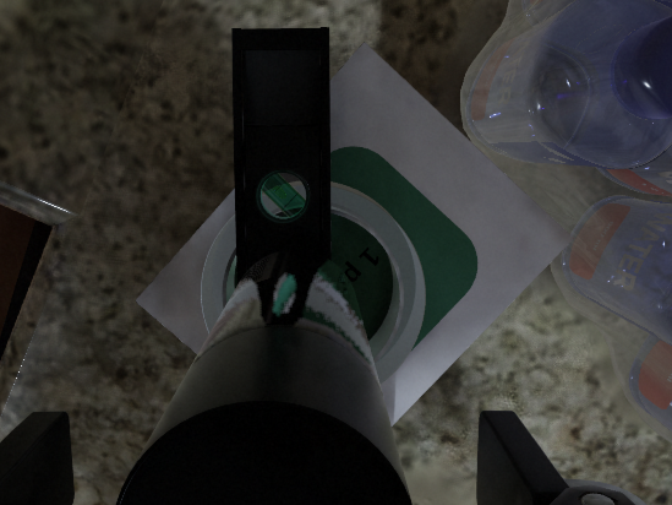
Input: i need the depth for the clear tape roll seen at (406, 329)
(Unit: inches)
Output: About 12.0 inches.
Input: Quick one: depth of point (644, 438), in inches?
Output: About 16.4 inches.
Input: Let me know whether the spray can seen at (321, 298) is farther from the camera than 10 inches. (Y/N)
Output: N.
